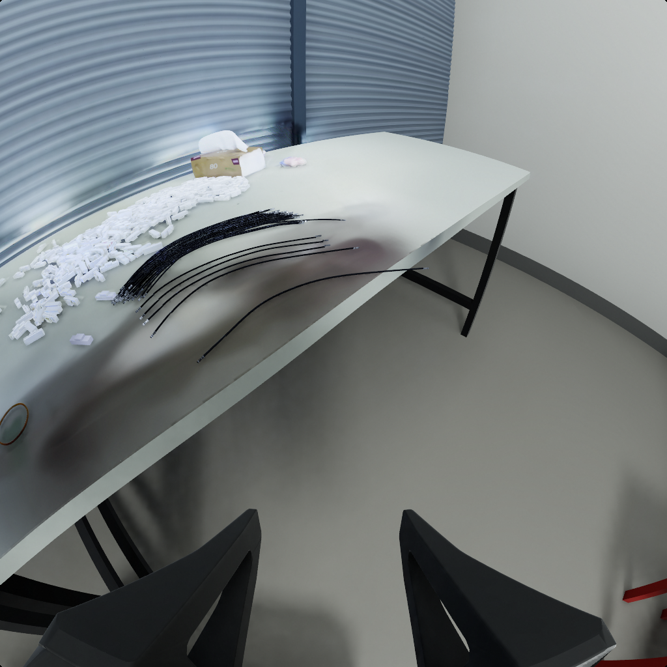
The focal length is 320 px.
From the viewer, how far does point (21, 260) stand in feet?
1.321

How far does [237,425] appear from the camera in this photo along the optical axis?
1016mm

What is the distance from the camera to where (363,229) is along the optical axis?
41.8 centimetres

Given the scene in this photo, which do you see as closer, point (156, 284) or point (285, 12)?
point (156, 284)

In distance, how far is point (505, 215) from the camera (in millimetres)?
944

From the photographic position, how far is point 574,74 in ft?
3.027

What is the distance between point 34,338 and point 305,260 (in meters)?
0.331

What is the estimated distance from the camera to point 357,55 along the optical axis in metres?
0.896

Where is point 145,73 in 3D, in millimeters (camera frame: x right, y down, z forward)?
(-433, -599, 485)

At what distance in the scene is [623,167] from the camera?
3.354ft

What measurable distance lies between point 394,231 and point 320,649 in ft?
3.052

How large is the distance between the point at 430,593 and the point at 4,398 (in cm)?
37.6

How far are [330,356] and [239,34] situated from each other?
44.81 inches

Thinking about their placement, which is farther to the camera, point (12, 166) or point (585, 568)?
point (585, 568)

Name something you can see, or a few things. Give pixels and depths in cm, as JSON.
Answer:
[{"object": "brown box", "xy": [227, 157], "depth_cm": 56.4}]

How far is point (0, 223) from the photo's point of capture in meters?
0.401

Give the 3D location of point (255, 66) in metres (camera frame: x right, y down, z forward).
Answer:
(-0.221, -0.752, 0.678)
